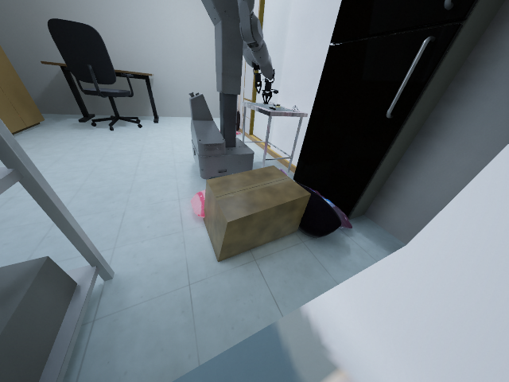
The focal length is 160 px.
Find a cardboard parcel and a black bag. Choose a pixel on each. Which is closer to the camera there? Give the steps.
Cardboard parcel: at (243, 225), depth ≈ 72.6 cm
Black bag: at (316, 225), depth ≈ 88.9 cm
Depths: 72.6 < 88.9
Answer: cardboard parcel
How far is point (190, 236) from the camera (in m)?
0.90
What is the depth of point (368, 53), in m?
0.83
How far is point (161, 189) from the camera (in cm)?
124.2
